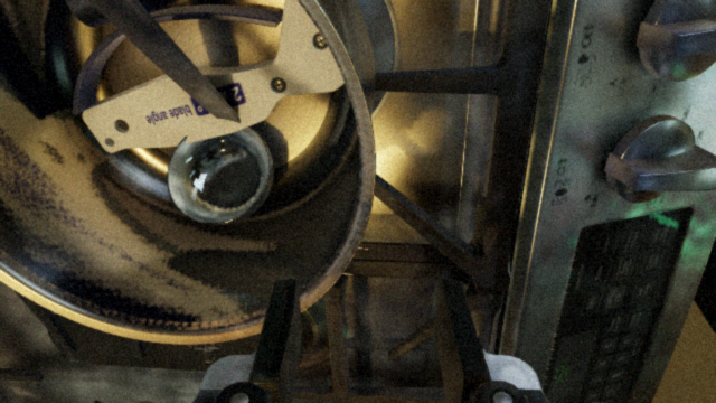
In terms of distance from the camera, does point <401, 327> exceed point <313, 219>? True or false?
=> True
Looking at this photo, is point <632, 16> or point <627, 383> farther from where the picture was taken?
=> Point <627, 383> is further.
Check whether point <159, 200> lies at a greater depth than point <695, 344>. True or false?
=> False
